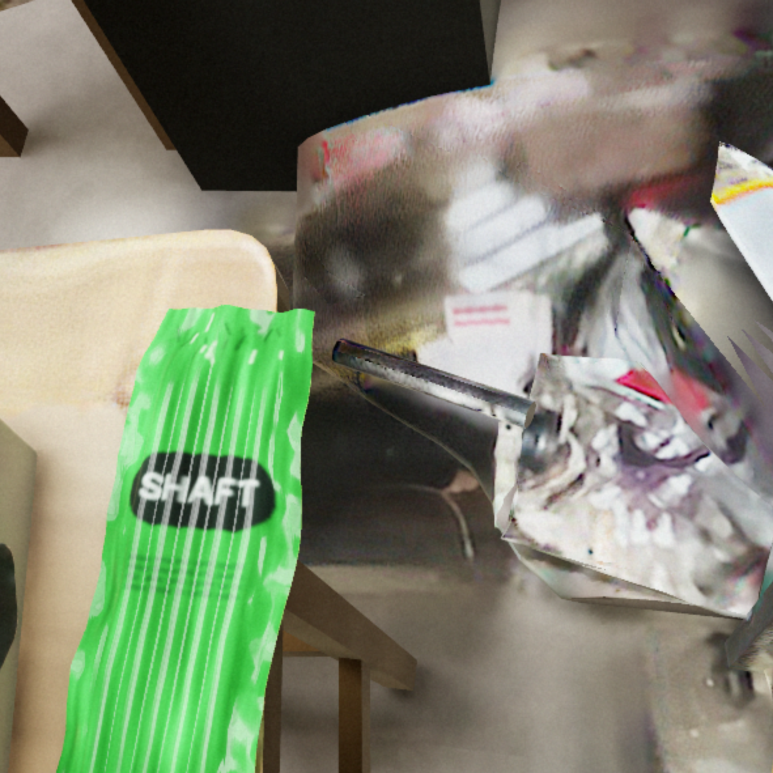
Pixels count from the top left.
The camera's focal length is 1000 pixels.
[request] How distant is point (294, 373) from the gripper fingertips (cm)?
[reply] 21.7 centimeters.
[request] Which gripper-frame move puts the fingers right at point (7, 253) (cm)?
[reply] 13.9 centimeters left; 3.3 centimeters up; 26.9 centimeters forward.
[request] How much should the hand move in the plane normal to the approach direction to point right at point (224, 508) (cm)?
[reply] 5.0 centimeters left; 4.4 centimeters down.
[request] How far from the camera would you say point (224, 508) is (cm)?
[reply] 30.7 centimeters.
